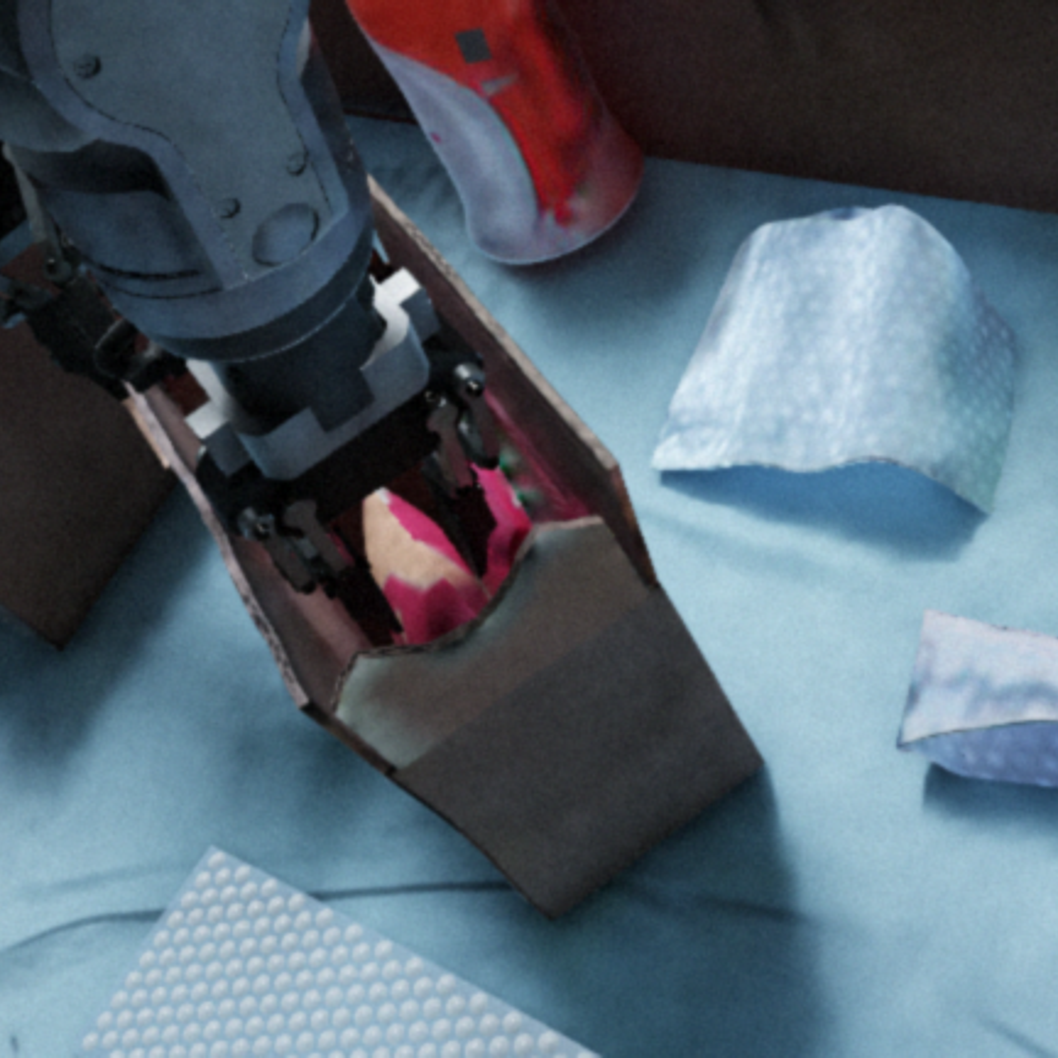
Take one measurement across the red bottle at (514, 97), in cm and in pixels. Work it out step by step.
True span: about 8.4 cm
Opposite edges: (429, 141), (585, 61)
Span in the image = sqrt((585 - 429)^2 + (141 - 61)^2) = 175 px
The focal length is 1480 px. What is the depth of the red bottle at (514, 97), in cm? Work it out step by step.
Distance from the camera = focal length * true span / span in the image = 1480 * 8.4 / 175 = 71.0 cm
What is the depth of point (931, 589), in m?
0.584
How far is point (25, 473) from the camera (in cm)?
73.1
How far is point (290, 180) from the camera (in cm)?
30.7
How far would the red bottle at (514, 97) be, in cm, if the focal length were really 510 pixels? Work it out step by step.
Distance from the camera = focal length * true span / span in the image = 510 * 8.4 / 175 = 24.5 cm
